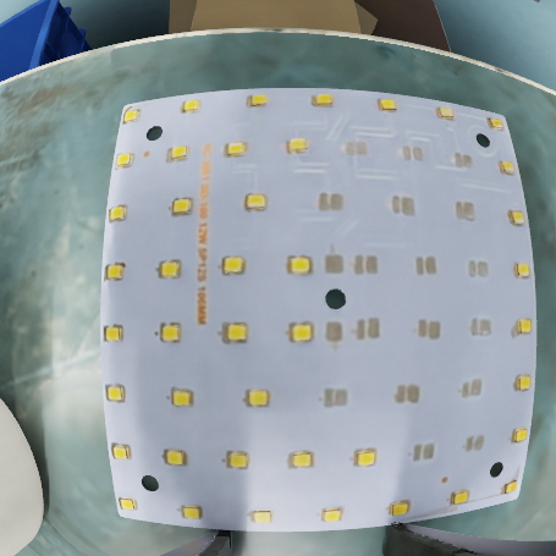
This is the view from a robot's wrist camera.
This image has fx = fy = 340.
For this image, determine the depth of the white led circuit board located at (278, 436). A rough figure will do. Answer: 6 centimetres
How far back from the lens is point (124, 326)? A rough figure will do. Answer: 7 centimetres
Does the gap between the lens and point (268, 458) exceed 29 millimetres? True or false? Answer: True
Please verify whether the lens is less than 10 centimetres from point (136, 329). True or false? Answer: True
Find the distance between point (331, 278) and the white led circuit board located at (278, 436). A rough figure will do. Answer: 3 centimetres
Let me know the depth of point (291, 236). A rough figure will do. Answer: 7 centimetres
